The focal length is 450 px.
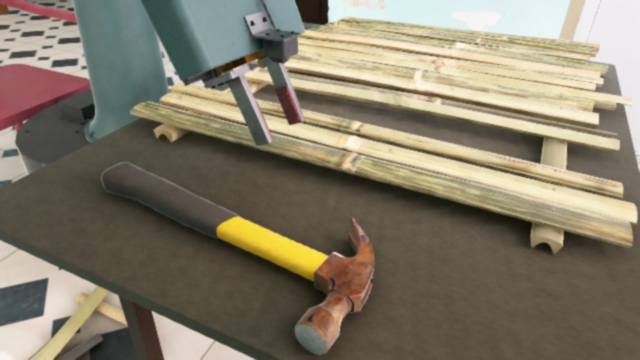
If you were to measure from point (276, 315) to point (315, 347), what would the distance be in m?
0.049

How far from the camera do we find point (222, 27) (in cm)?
37.9

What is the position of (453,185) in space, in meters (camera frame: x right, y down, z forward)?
(0.140, 0.006, 0.470)

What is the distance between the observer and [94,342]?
35.42 inches

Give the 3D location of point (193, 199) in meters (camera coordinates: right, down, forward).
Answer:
(-0.123, 0.019, 0.436)

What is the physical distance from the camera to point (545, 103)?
26.32 inches

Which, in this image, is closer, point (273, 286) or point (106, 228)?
point (273, 286)

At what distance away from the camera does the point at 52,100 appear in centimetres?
126.0

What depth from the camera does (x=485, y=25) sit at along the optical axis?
63.15 inches

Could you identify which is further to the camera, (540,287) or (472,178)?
(472,178)

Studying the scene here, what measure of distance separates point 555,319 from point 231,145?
40.8 centimetres

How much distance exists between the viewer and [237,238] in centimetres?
40.0

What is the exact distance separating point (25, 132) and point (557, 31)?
163.1cm

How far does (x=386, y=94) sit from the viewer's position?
0.672m

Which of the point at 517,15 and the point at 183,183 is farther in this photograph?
the point at 517,15

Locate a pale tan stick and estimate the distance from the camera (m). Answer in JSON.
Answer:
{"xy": [111, 312], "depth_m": 0.960}

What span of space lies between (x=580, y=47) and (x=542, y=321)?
2.456ft

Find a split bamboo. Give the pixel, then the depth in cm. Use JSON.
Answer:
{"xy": [581, 217], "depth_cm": 42.9}

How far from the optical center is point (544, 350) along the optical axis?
1.092 feet
